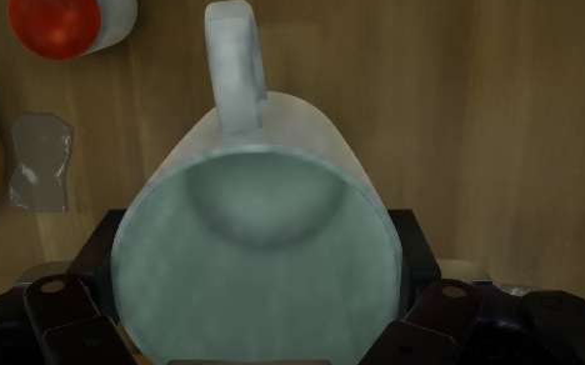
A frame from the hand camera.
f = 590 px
how much behind the point at (356, 355) is the point at (278, 210)
Answer in centimetres.

7.0 cm

What distance is the point at (124, 155) from the camera at (centimetres)?

26.6 cm

The point at (141, 296) and the point at (278, 210): distance (centimetres)?

7.8 cm

Depth of the point at (141, 296) from the viewer (centimetres)?

16.0 cm

The point at (573, 69) — depth (centimetres)?

25.5 cm

What's the range from the camera to the point at (380, 84) (centimetres)?

25.6 cm

Could you estimate how far the point at (171, 198) is from the camera (centimetres)?

19.9 cm

